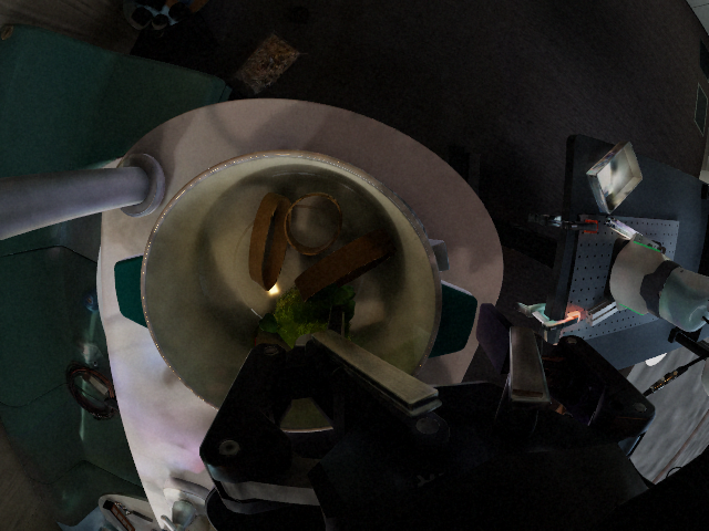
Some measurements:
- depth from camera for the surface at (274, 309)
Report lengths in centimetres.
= 17.7
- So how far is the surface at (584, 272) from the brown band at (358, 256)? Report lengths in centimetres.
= 63.8
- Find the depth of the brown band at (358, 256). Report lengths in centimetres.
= 14.6
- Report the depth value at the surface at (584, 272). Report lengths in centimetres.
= 55.4
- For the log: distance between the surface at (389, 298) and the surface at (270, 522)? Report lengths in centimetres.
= 22.7
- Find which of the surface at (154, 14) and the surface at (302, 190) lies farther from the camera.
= surface at (154, 14)
